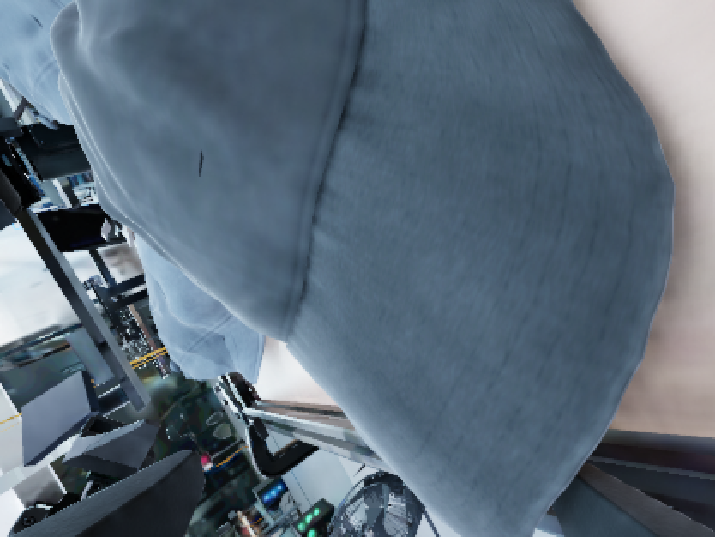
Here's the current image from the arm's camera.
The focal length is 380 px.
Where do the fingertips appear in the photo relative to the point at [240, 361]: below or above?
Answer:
below
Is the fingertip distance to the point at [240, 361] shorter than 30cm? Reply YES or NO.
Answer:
YES
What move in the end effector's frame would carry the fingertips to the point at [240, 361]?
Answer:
10.9cm to the left, 7.9cm down, 18.7cm forward
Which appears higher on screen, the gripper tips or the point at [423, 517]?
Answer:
the gripper tips
